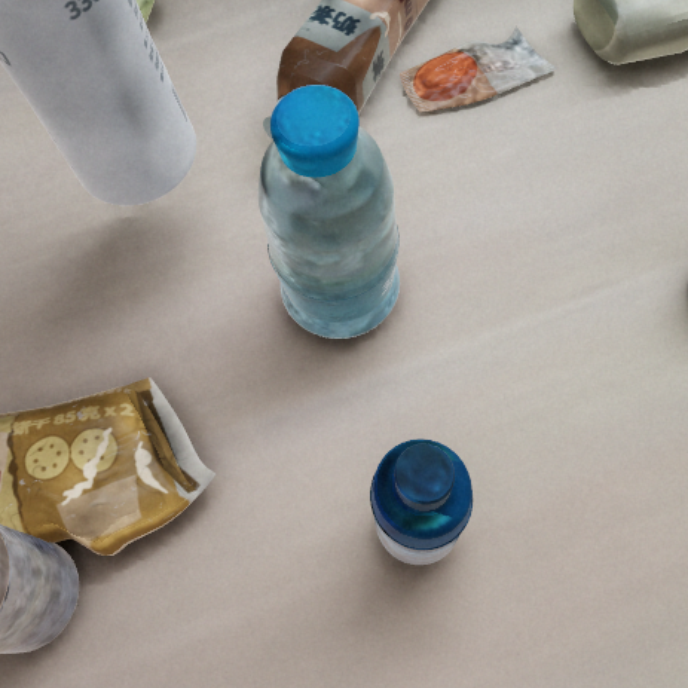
- the camera and pixel (568, 317) less than 27 centimeters apart? Yes or no?
- No.
- Report the point-to-point distance between the yellow biscuit pack at (30, 465) and the cream bottle at (645, 9).
- About 43.2 centimeters.
- Is the yellow biscuit pack at (30, 465) or is the pale blue bottle at (308, 232) the farther one from the camera?
- The yellow biscuit pack.
- Would the cream bottle at (645, 9) be more than 21 centimeters from the camera in this shot? Yes or no?
- Yes.
- How far back from the lens is the white bottle at (103, 49)?
- About 29.6 centimeters.
- Is pixel (97, 164) or pixel (89, 311) the nearer one?
- Pixel (97, 164).
- how far apart the pale blue bottle at (308, 232) and pixel (97, 164)
- About 11.5 centimeters.
- Estimate the camera's range to pixel (569, 92).
- About 48.1 centimeters.
